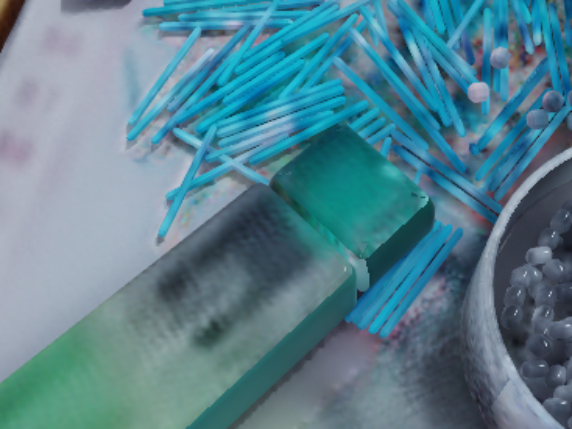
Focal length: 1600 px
Question: how far is it the bead tin seen at (x=508, y=403) to the clear green tube seen at (x=223, y=339)
[cm]
Answer: 3.4 centimeters.

Question: Need depth of the clear green tube seen at (x=223, y=339) from the camera. [cm]
Answer: 18.9 centimeters.

Question: Give the depth of the point at (x=381, y=245) relative to the camera. [cm]
Answer: 19.7 centimeters.

Question: The point at (x=128, y=379) to the point at (x=544, y=117), how far (cm)?
Answer: 6.7 centimeters.

